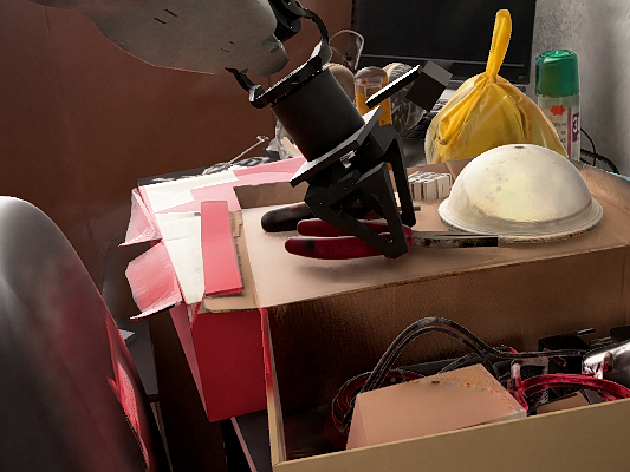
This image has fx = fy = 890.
Depth comparison between the point at (562, 460) and the point at (234, 318): which is farther? Answer: The point at (234, 318)
distance from camera to the white round dome near (549, 200)? (Unit: cm) Answer: 73.8 centimetres
The point at (408, 356) is how far from the camera? (Unit: cm) Answer: 72.4 centimetres
